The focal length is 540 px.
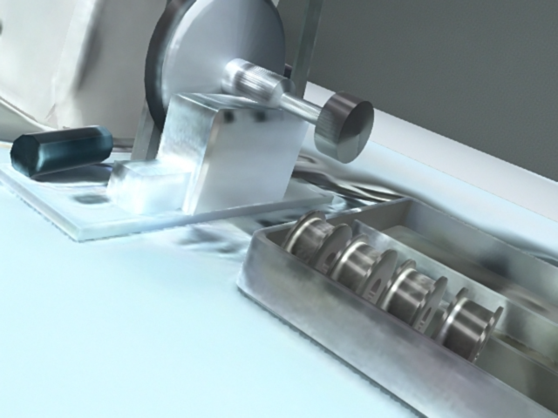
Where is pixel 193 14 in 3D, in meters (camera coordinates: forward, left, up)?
(0.163, 0.026, 0.059)

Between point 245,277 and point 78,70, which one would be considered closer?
point 245,277

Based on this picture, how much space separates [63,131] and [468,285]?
125 mm

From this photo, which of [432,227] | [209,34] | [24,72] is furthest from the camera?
[432,227]

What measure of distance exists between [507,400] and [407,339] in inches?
0.80

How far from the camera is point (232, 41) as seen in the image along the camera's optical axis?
18.0cm

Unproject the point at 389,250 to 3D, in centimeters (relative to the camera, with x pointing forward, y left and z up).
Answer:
(12.3, -2.5, -0.9)

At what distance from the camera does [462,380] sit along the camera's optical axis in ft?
0.331

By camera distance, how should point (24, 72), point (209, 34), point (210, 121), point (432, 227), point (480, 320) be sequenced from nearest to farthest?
1. point (480, 320)
2. point (210, 121)
3. point (209, 34)
4. point (24, 72)
5. point (432, 227)

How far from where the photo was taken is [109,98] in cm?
20.3

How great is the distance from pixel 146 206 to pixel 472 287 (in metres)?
0.098

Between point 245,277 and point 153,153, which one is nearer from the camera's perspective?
point 245,277

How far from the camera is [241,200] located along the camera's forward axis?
0.179 metres

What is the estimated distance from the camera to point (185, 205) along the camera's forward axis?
156mm

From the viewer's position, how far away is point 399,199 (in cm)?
22.2

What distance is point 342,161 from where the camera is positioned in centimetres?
16.8

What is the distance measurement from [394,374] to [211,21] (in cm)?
11.9

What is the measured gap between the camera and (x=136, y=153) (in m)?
0.196

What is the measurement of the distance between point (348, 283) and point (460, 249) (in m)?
0.121

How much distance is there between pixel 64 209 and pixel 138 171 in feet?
0.069

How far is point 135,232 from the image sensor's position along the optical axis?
14.0 cm

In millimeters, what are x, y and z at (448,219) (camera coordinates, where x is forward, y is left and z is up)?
(227, -72, -4)

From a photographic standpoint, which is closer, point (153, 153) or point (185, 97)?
point (185, 97)
